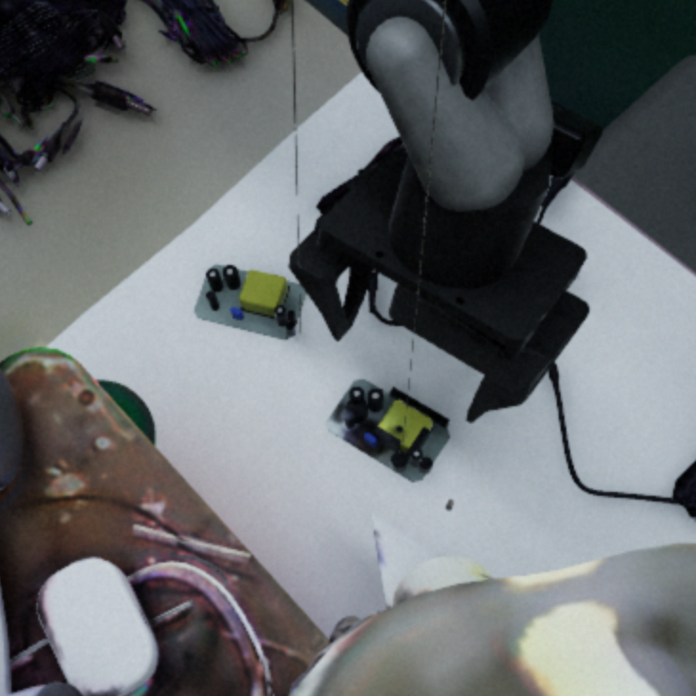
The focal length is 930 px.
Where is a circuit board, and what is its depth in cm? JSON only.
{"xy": [365, 424], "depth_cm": 54.8}
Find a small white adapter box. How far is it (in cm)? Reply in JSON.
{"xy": [107, 656], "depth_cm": 43.1}
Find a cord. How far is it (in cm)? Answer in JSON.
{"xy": [216, 40], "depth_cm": 63.4}
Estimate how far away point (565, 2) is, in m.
1.48
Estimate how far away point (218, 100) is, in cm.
63.3
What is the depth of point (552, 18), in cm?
147.2
